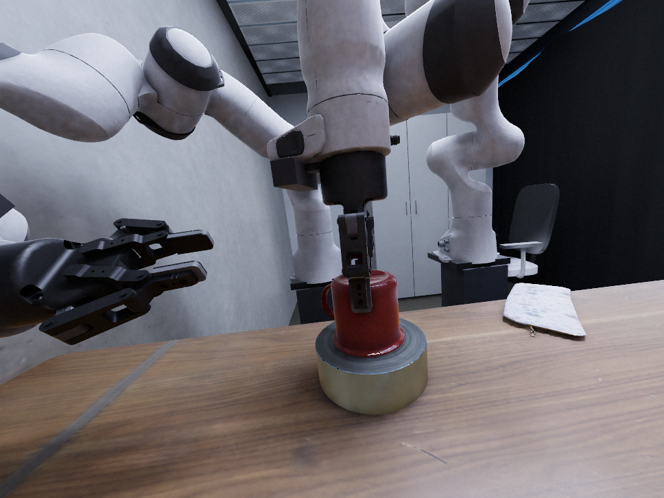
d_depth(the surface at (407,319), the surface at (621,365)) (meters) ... 0.173
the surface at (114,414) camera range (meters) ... 0.294
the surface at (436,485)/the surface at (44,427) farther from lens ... surface at (44,427)
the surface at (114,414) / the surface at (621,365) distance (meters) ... 0.607
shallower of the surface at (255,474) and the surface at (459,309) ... surface at (255,474)
